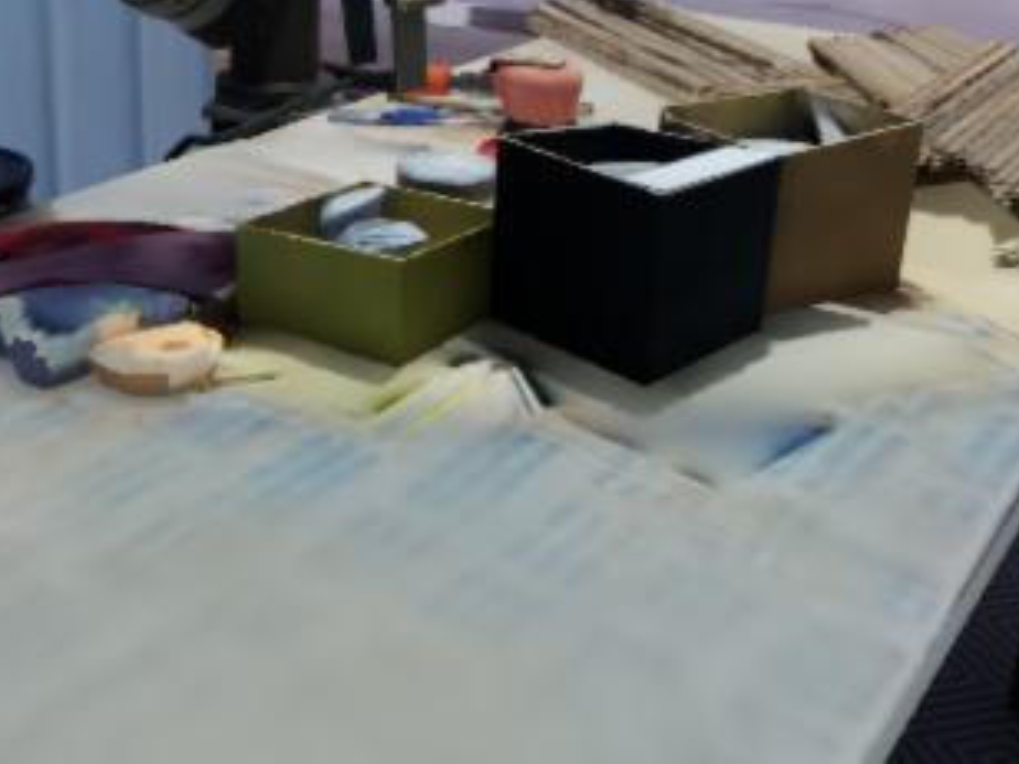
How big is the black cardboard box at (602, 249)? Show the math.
Actual size ≈ 17.7 cm
Edge pixels: (493, 236), (767, 269)
Size in pixels = √((767 - 493)² + (269 - 236)²) = 276 px
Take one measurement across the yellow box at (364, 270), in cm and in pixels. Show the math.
Actual size ≈ 16.8 cm
Edge pixels: (235, 242), (489, 297)
Size in pixels = √((489 - 235)² + (297 - 242)²) = 260 px
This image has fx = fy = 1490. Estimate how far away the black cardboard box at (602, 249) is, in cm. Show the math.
Distance from the camera = focal length · actual size / size in pixels = 1490 · 17.7 / 276 = 95.6 cm
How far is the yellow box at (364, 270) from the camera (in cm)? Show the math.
Distance from the camera = focal length · actual size / size in pixels = 1490 · 16.8 / 260 = 96.3 cm
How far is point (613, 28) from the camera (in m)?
1.696
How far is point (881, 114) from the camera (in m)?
1.027
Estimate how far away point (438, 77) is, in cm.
128.5
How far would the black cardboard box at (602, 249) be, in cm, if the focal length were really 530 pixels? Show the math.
Distance from the camera = focal length · actual size / size in pixels = 530 · 17.7 / 276 = 34.0 cm
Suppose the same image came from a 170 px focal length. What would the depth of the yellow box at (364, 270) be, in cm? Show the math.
Distance from the camera = focal length · actual size / size in pixels = 170 · 16.8 / 260 = 11.0 cm
